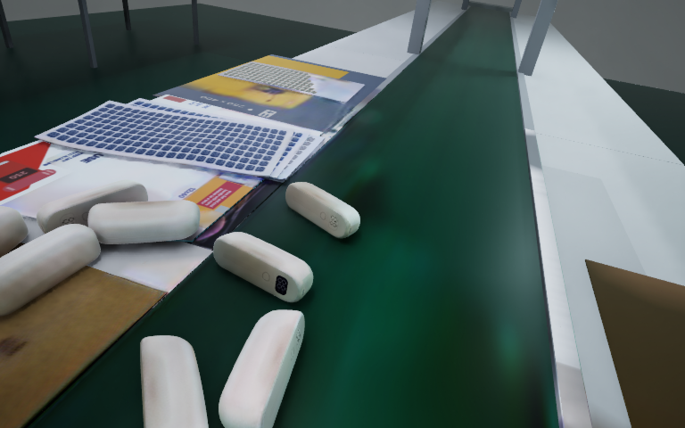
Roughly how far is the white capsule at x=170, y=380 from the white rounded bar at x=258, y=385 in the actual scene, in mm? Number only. 58
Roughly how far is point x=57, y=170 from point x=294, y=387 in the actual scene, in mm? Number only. 442
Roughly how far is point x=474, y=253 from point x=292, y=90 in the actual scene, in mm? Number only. 637
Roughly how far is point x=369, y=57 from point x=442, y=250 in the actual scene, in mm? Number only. 1076
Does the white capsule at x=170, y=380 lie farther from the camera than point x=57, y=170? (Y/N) N.
